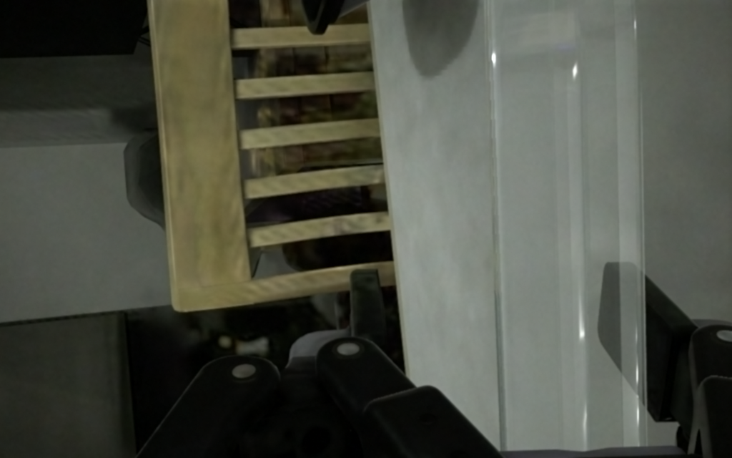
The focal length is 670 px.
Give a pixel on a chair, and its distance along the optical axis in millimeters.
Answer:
(185,84), 838 millimeters

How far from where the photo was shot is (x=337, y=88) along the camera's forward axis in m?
0.859

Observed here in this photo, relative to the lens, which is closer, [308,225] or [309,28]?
[309,28]

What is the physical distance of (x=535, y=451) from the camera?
100 mm

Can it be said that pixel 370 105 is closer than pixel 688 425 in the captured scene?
No

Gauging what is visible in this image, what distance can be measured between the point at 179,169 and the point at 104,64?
1.197 meters

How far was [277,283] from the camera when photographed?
32.22 inches

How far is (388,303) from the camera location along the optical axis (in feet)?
7.044

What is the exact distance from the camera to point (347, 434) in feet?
0.397

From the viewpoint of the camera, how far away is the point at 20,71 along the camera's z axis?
183.8 centimetres

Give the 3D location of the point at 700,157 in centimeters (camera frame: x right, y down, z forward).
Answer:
(9.7, -2.1, 19.4)

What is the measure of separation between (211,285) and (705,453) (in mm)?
760

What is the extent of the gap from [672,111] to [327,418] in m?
0.148

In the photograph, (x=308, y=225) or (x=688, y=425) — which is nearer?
(x=688, y=425)

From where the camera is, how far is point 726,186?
0.612 ft

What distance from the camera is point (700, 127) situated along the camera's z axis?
194 millimetres

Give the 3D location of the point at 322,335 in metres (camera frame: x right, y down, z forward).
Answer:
(-0.009, 0.022, 0.138)

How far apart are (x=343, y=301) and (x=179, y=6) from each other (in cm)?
140.7
